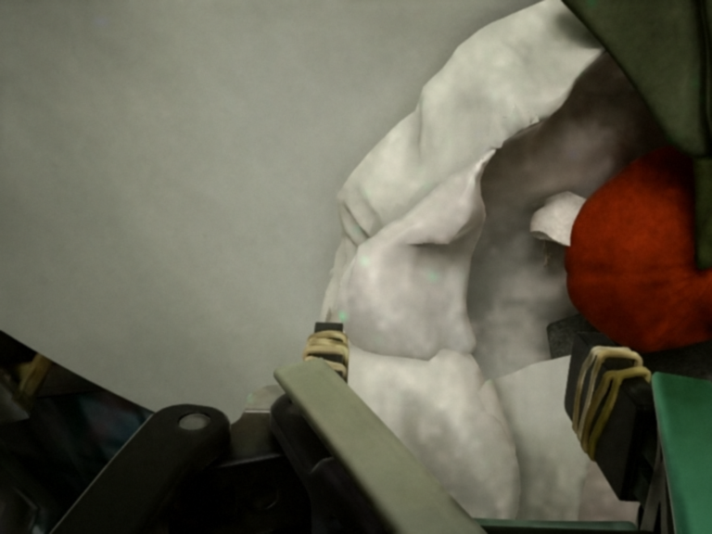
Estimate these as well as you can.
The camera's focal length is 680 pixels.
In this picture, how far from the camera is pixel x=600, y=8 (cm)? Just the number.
19.9
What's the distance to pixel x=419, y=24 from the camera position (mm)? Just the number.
244
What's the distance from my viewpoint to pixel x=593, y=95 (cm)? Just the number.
24.7
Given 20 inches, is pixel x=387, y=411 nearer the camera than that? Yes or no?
Yes
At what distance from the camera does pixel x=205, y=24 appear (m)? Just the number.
0.249
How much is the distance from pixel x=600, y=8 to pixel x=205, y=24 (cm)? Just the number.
13.6
